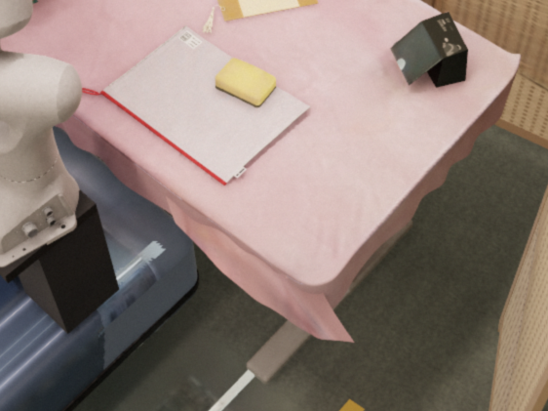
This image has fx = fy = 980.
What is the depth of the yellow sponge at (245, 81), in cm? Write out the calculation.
True span ≈ 11.5 cm
Edge pixels: (220, 70), (271, 94)
Span in pixels = √((271 − 220)² + (94 − 70)²) = 56 px
Depth = focal length × true span ÷ span in pixels = 980 × 11.5 ÷ 56 = 201.2 cm
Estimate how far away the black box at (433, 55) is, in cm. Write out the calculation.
True span ≈ 13.9 cm
Edge pixels: (401, 71), (463, 41)
Span in pixels = √((463 − 401)² + (71 − 41)²) = 69 px
Depth = focal length × true span ÷ span in pixels = 980 × 13.9 ÷ 69 = 197.4 cm
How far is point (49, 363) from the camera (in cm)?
202.4
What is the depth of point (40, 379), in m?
2.014
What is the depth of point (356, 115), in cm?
198.9
